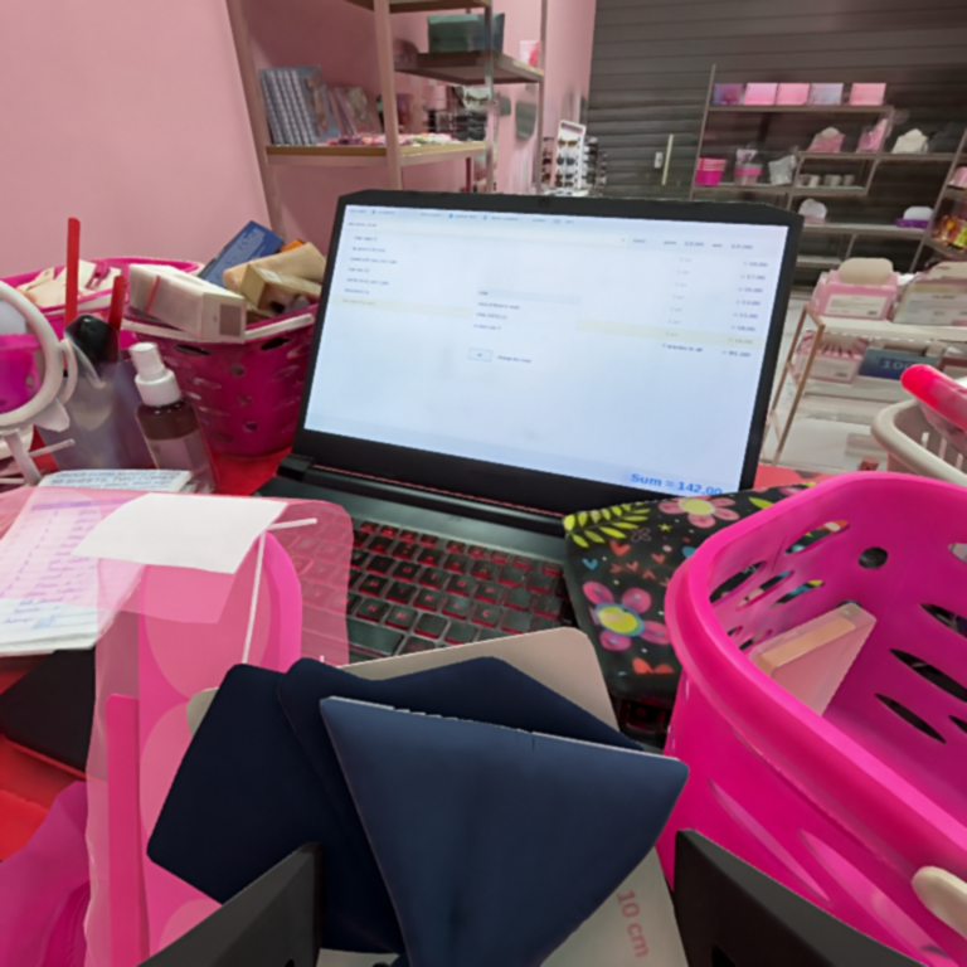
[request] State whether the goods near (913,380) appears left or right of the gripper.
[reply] right
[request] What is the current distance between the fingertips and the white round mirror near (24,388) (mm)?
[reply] 437mm
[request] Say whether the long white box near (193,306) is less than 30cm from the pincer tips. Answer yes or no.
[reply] no
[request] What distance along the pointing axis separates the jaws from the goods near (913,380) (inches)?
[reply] 9.3in
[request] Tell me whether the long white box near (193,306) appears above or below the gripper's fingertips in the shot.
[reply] above
